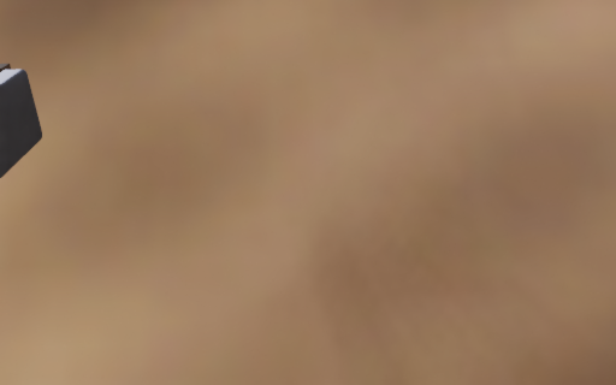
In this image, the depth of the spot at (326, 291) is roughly 17.6 cm.
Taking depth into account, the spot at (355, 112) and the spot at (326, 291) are 5.6 cm apart.
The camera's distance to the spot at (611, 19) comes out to 19.7 cm.
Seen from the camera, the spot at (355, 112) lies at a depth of 19.2 cm.
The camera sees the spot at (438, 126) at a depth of 18.9 cm.
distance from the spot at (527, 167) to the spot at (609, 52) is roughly 4.7 cm
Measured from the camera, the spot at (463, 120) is 18.9 cm away.
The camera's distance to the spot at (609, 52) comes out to 19.4 cm.
